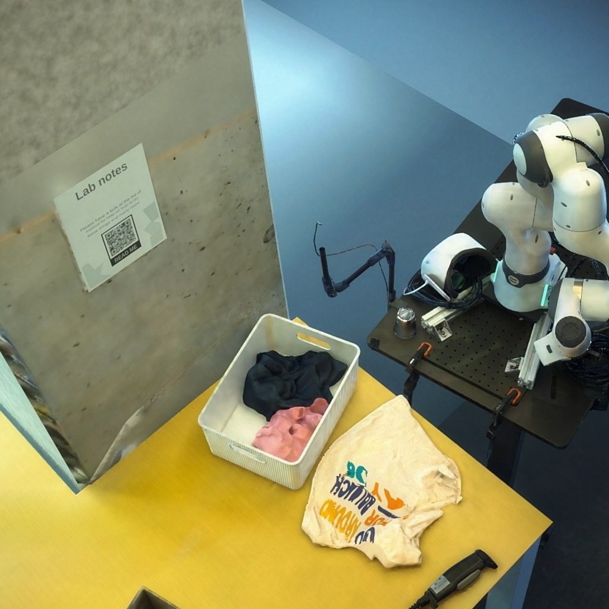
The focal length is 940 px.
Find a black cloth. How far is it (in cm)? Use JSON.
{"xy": [273, 369], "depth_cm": 248.5}
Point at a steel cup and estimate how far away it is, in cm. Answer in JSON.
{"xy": [405, 315], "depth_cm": 252.9}
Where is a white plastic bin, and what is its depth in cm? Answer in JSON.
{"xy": [228, 416], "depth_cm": 249.8}
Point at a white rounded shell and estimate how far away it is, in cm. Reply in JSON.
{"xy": [460, 249], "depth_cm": 254.1}
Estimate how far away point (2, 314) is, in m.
1.861
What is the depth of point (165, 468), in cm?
243.9
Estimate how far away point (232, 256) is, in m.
2.321
